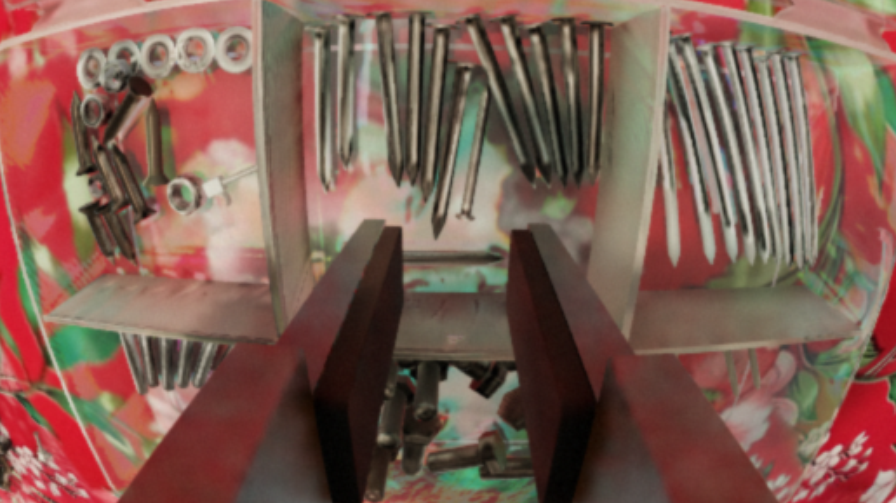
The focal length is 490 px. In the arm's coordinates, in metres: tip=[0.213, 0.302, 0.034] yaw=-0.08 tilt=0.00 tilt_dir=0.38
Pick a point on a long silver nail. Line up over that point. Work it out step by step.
Long silver nail: at (809, 169)
Spot straight below the gripper: (455, 199)
Gap right in the image ~ 0.103 m
Gap up in the image ~ 0.015 m
Image right, in the arm's axes = (cos(yaw), sin(yaw)) = (cos(-0.08), sin(-0.08)) = (0.997, -0.080)
Image up, in the arm's axes = (-sin(yaw), cos(yaw)) = (0.080, 0.997)
Move = gap right * image right + gap up * image up = 0.103 * (0.997, -0.080) + 0.015 * (0.080, 0.997) = (0.104, 0.007) m
New position = tip + move = (0.213, 0.302) + (0.104, 0.007) = (0.317, 0.309) m
Distance to move = sqrt(0.104**2 + 0.007**2) = 0.104 m
Already lined up (within 0.02 m)? 0.104 >= 0.02, so no
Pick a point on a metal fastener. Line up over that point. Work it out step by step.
Metal fastener: at (444, 176)
Spot straight below the gripper: (455, 199)
Gap right in the image ~ -0.003 m
Gap up in the image ~ 0.008 m
Image right, in the arm's axes = (cos(yaw), sin(yaw)) = (cos(-0.08), sin(-0.08)) = (0.997, -0.080)
Image up, in the arm's axes = (-sin(yaw), cos(yaw)) = (0.080, 0.997)
Move = gap right * image right + gap up * image up = -0.003 * (0.997, -0.080) + 0.008 * (0.080, 0.997) = (-0.002, 0.008) m
New position = tip + move = (0.213, 0.302) + (-0.002, 0.008) = (0.211, 0.310) m
Distance to move = sqrt((-0.002)**2 + 0.008**2) = 0.008 m
Already lined up (within 0.02 m)? 0.008 < 0.02, so yes
